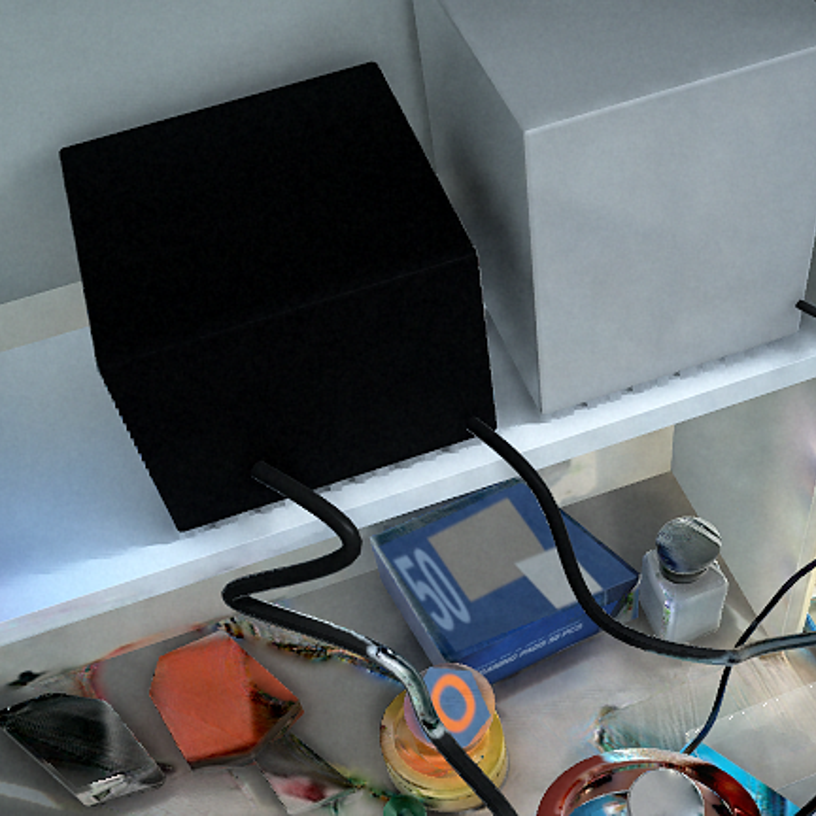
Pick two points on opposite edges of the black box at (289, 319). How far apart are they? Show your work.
Physical size ≈ 17.6 cm
Endpoints: (227, 102), (336, 482)
Size in the image = √((336 − 227)² + (482 − 102)²) = 395 px
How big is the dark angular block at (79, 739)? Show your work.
Physical size ≈ 9.6 cm
Endpoints: (34, 698), (137, 791)
Size in the image = √((137 − 34)² + (791 − 698)²) = 139 px
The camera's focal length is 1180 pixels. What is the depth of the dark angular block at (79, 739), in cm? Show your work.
Depth = focal length × physical size / size in the image = 1180 × 9.6 / 139 = 81.5 cm
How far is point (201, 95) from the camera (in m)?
0.546
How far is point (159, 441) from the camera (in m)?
0.470
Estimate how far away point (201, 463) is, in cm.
48.8
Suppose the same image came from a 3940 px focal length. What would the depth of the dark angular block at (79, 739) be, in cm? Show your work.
Depth = focal length × physical size / size in the image = 3940 × 9.6 / 139 = 272.1 cm
